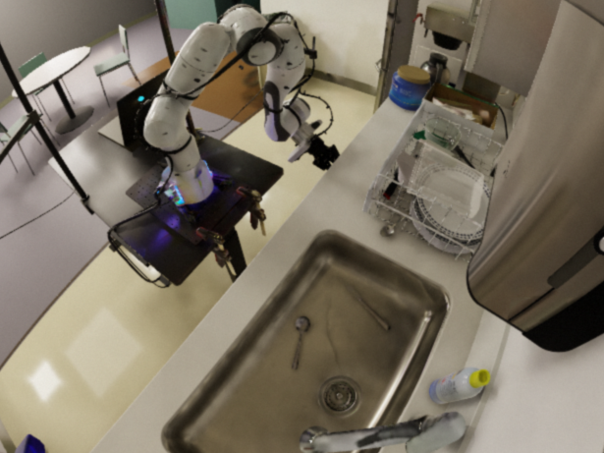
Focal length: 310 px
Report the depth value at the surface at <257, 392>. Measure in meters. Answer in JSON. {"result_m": 0.737}
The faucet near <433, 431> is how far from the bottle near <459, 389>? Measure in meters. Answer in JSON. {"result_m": 0.112}
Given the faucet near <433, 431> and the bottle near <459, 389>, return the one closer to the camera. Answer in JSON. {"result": "faucet"}
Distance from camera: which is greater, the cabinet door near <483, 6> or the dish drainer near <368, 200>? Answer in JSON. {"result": "dish drainer"}
